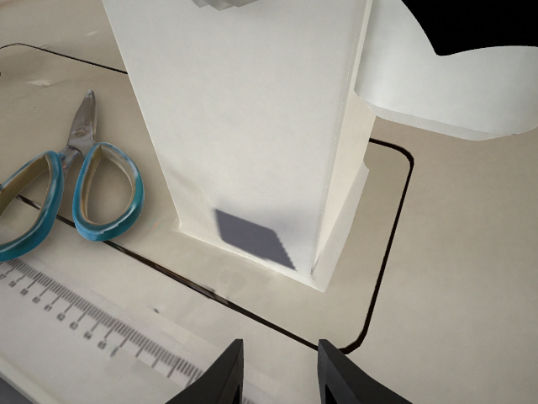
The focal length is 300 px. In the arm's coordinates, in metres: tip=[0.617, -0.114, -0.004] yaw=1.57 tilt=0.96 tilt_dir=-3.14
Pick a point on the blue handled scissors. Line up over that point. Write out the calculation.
Blue handled scissors: pixel (85, 143)
Going straight down, the gripper lands at: (278, 379)
Gap right in the image ≈ -0.153 m
Gap up in the image ≈ 0.168 m
Image right, in the arm's axes = (cos(yaw), sin(yaw)) = (cos(1.57), sin(1.57)) = (0.001, 1.000)
Image up, in the arm's axes = (-sin(yaw), cos(yaw)) = (-1.000, 0.001)
Move = gap right × image right + gap up × image up = -0.153 × (0.001, 1.000) + 0.168 × (-1.000, 0.001) = (-0.168, -0.153) m
Target = tip + move = (0.617, -0.114) + (-0.168, -0.153) = (0.449, -0.267) m
Distance to move = √((-0.168)² + (-0.153)²) = 0.227 m
Already lined up (within 0.02 m)? 0.227 ≥ 0.02, so no
